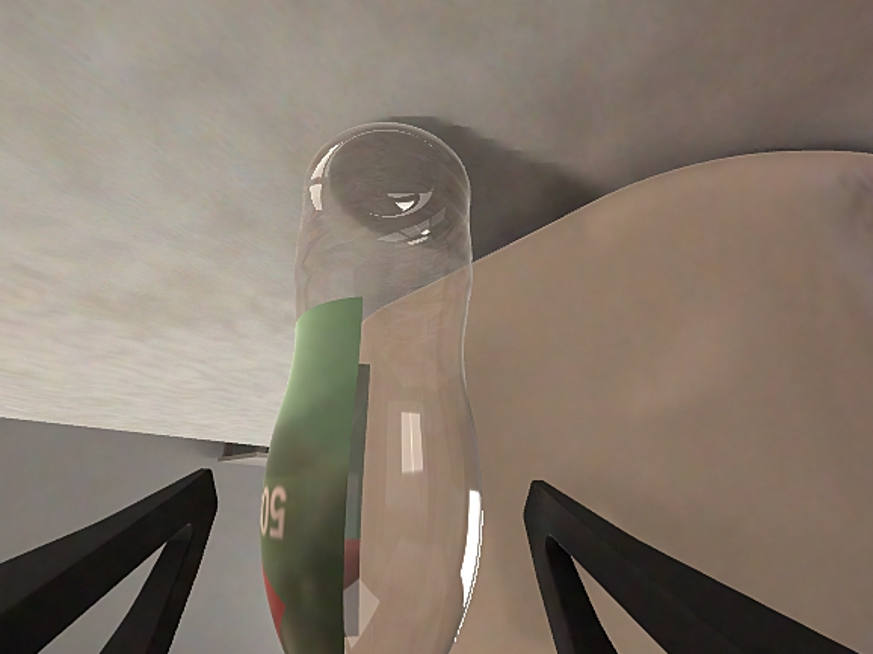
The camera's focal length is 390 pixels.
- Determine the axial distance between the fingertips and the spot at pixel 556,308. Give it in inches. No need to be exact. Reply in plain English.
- The approach depth from the fingertips to the spot at pixel 556,308 is about 2 in.
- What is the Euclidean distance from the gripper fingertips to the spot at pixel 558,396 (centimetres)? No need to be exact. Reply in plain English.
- The gap from the gripper tips to the spot at pixel 558,396 is around 7 cm.
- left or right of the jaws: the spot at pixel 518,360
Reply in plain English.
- The spot at pixel 518,360 is positioned to the gripper's right.
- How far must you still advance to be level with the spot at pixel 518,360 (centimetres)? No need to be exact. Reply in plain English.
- Along the gripper's pointing direction, the spot at pixel 518,360 lies ahead of the fingertips by 5 cm.
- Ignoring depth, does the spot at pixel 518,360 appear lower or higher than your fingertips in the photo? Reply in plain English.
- The spot at pixel 518,360 is higher in the photo.
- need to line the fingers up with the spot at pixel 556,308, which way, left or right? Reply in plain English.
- To bring the tool in line with the spot at pixel 556,308, nudge it right.
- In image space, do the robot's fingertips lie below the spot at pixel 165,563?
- No.
